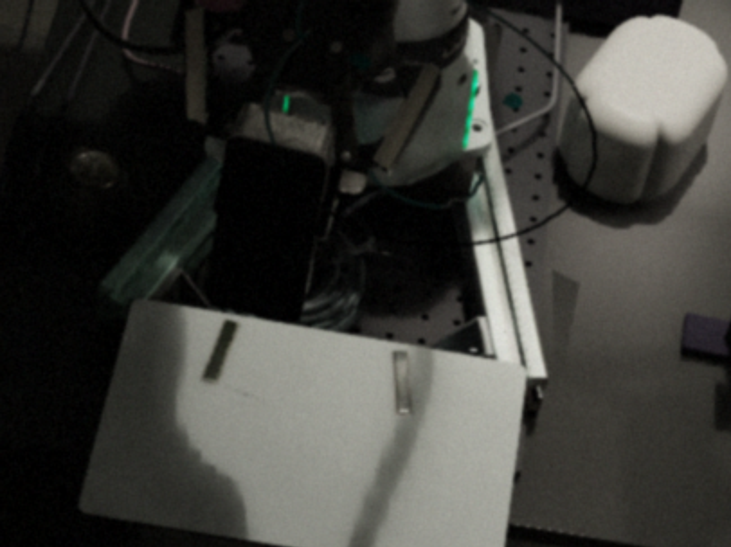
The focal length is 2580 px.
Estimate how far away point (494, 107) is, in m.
2.20
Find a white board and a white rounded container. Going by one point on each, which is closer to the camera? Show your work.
White board: at (274, 472), depth: about 184.9 cm
White rounded container: at (670, 83), depth: about 212.6 cm
Compare the depths: 184.9 < 212.6
Closer to the camera: white board
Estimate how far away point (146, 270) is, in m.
1.98
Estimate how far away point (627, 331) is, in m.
2.07
